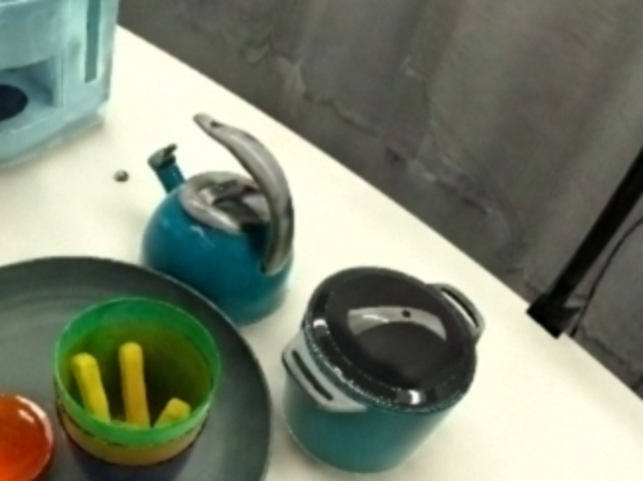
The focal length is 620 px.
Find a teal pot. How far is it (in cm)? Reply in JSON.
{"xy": [369, 444], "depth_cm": 36.1}
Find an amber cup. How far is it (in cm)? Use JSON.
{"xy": [174, 444], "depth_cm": 27.9}
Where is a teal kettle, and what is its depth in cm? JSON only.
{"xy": [251, 274], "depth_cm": 44.0}
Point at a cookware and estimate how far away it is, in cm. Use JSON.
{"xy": [383, 353], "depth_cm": 34.9}
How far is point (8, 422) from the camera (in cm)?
36.6
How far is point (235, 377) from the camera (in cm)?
41.3
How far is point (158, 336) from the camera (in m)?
0.32
